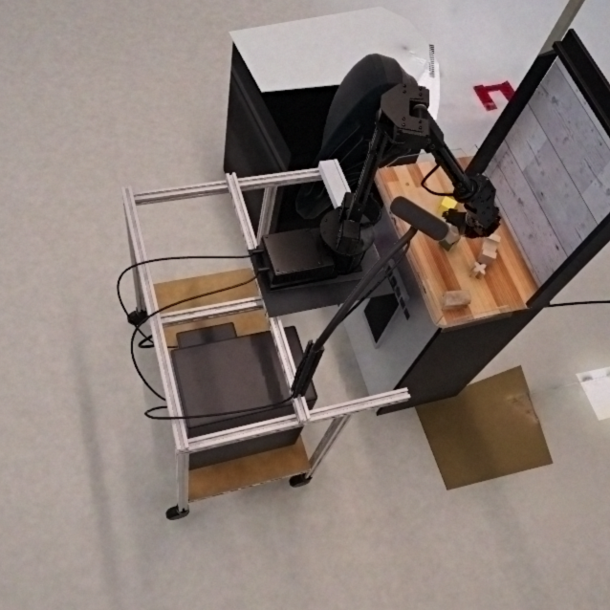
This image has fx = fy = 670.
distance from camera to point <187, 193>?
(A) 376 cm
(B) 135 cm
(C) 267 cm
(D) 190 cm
B
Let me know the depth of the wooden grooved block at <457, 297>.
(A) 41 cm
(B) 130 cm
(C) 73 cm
B
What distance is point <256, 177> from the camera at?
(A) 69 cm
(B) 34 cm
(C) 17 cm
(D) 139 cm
D
